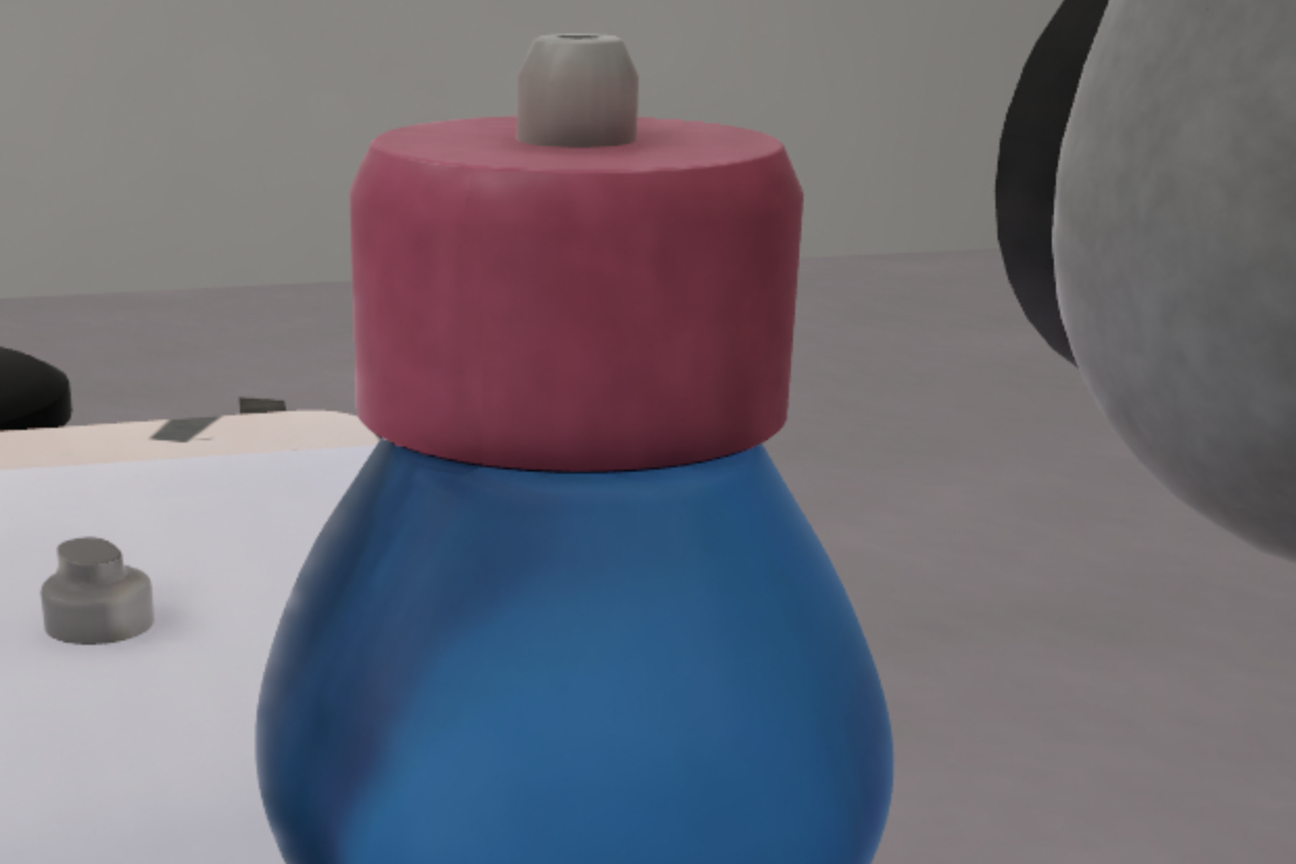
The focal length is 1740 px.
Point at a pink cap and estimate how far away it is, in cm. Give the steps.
Pixel: (574, 345)
Edges: (351, 253), (798, 253)
Apparent size = 798 - 351 = 447 px
Physical size ≈ 3.6 cm
Distance from the camera = focal length * physical size / apparent size = 1740 * 3.6 / 447 = 14.0 cm
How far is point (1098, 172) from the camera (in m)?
0.305
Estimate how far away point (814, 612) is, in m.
0.137
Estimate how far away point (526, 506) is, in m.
0.133
